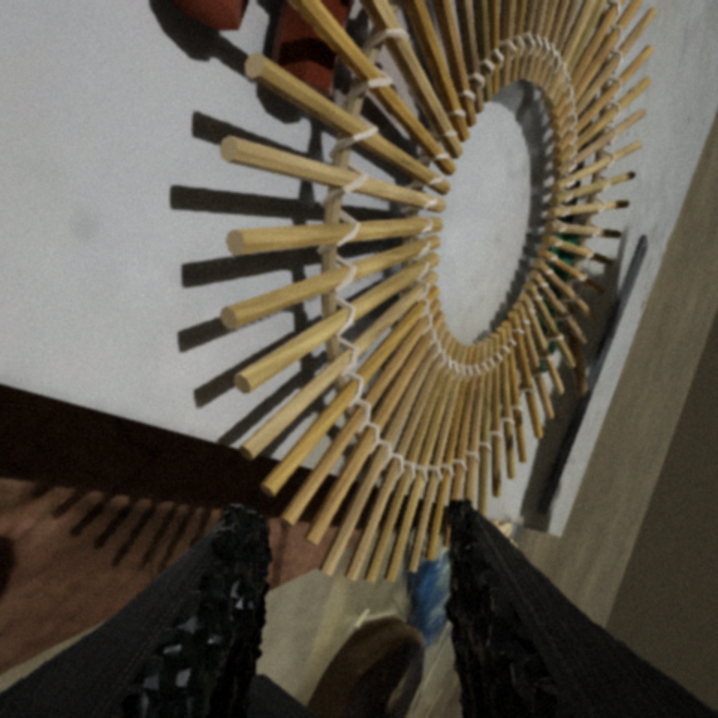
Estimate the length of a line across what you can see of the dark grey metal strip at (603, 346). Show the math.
Physical size ≈ 26.1 cm
Edges: (540, 514), (646, 236)
Apparent size = √((646 − 540)² + (514 − 236)²) = 298 px
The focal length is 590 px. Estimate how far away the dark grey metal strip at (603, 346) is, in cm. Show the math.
Distance = focal length × physical size ÷ apparent size = 590 × 26.1 ÷ 298 = 51.7 cm
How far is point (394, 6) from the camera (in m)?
0.160
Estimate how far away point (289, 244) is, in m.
0.143
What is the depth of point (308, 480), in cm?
18.3
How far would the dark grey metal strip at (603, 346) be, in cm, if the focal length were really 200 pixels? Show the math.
Distance = focal length × physical size ÷ apparent size = 200 × 26.1 ÷ 298 = 17.5 cm
